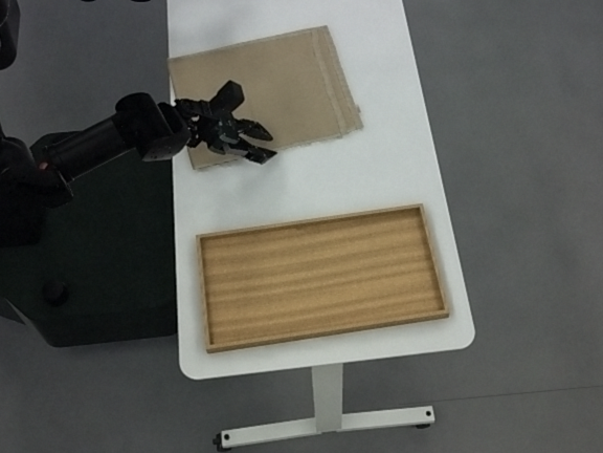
[request] In this picture, how far from the camera is the surface at (35, 94)?
1) 12.18 metres
2) 3.03 metres
3) 6.08 metres
[reply] 2)
[request] Which of the two, the wooden tray near (300, 335) or the surface at (250, 119), is further from the camera?
1) the wooden tray near (300, 335)
2) the surface at (250, 119)
[reply] 2)
[request] How far is the surface at (109, 68) from where the picture was taken?
1) 11.59 metres
2) 5.98 metres
3) 3.09 metres
4) 1.59 metres
[reply] 3)
[request] Depth-wise, the surface at (68, 253) or the surface at (436, 316): which comes first?
1) the surface at (68, 253)
2) the surface at (436, 316)
[reply] 2)
[request] I want to know how far the surface at (107, 109) is from the camera.
1) 2.99 metres
2) 1.60 metres
[reply] 1)
[request] how far the surface at (250, 119) from the wooden tray near (300, 335)
1) 0.56 metres
2) 2.72 metres
3) 0.95 metres
4) 1.61 metres
[reply] 1)
